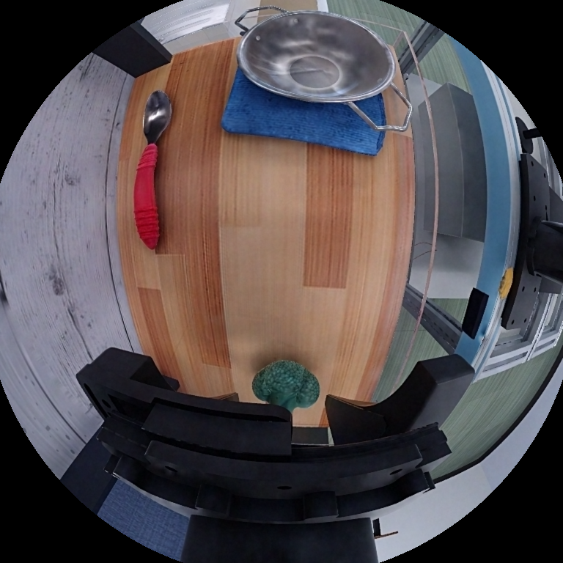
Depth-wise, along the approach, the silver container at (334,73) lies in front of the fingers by 0.021 m.
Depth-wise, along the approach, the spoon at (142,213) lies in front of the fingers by 0.023 m.
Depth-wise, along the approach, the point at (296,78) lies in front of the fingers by 0.023 m.
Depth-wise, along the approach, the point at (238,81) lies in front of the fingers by 0.027 m.
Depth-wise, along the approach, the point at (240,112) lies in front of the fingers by 0.027 m.
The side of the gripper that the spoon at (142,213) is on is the left.
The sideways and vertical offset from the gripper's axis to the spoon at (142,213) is 0.103 m left and 0.140 m up.
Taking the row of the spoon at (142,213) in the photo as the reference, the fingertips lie below it.
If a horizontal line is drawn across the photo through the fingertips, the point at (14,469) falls below it.
